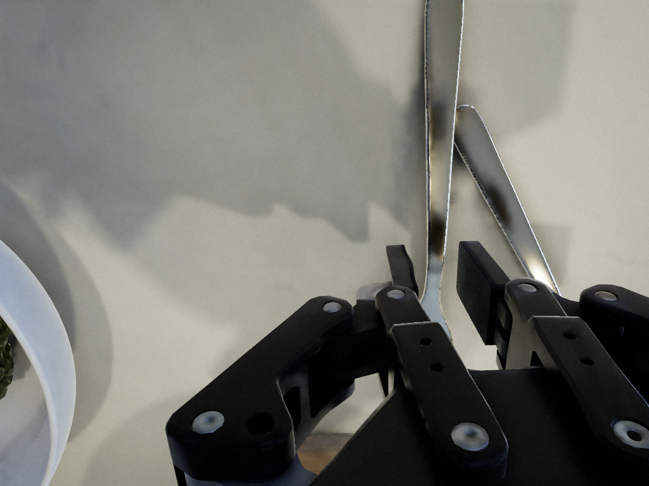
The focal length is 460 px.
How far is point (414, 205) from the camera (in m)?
0.19
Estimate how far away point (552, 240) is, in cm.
19.9
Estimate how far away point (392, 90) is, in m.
0.18
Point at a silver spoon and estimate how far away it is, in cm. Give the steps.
Location: (514, 223)
Opposite edges: (491, 210), (518, 197)
Apparent size = sqrt((518 - 491)^2 + (210 - 197)^2) = 30 px
Physical size ≈ 1.2 cm
Depth = focal length * physical size / apparent size = 460 * 1.2 / 30 = 18.4 cm
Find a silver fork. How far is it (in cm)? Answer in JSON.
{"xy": [438, 47], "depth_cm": 16.8}
